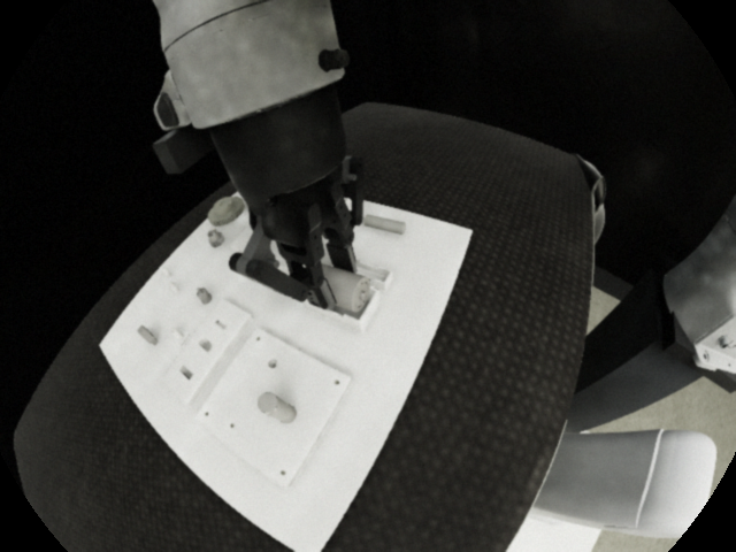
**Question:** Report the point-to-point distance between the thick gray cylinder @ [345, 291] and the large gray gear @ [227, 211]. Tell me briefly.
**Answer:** Estimated: 269 millimeters.

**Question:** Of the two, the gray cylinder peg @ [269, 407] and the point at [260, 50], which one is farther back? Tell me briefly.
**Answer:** The gray cylinder peg @ [269, 407] is further away.

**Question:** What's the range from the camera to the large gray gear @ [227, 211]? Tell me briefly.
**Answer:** It's roughly 382 millimeters from the lens.

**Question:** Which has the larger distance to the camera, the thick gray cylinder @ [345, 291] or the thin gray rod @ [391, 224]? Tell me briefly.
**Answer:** the thin gray rod

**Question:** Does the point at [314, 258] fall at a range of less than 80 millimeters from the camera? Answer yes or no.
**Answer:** No

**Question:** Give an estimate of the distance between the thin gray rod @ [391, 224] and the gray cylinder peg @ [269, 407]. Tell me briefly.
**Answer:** Somewhere around 238 millimeters.

